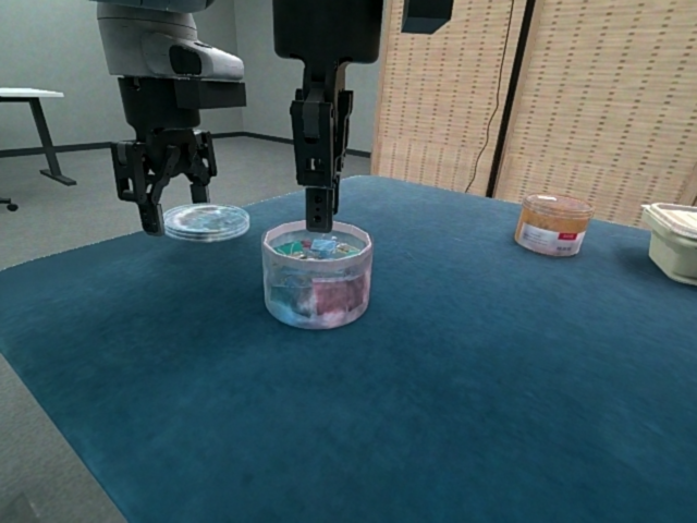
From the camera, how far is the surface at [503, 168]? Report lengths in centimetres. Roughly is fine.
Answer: 113
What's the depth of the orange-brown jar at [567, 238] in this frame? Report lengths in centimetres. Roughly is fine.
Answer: 45
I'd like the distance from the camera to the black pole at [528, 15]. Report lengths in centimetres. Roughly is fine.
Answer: 75
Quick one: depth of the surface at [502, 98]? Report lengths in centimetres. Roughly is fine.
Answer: 107
